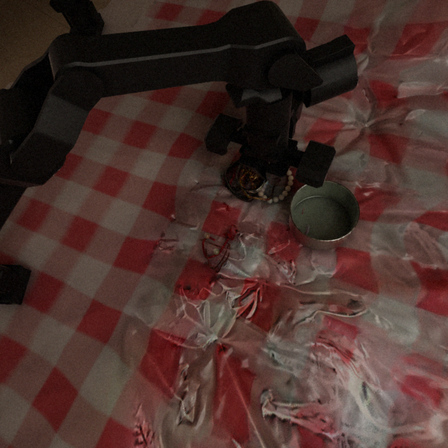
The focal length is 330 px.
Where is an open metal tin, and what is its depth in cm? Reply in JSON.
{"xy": [329, 203], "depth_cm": 54.8}
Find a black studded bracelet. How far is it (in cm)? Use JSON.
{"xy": [243, 199], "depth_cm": 56.6}
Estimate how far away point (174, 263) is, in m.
0.55
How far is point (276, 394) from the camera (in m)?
0.45
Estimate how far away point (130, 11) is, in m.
0.81
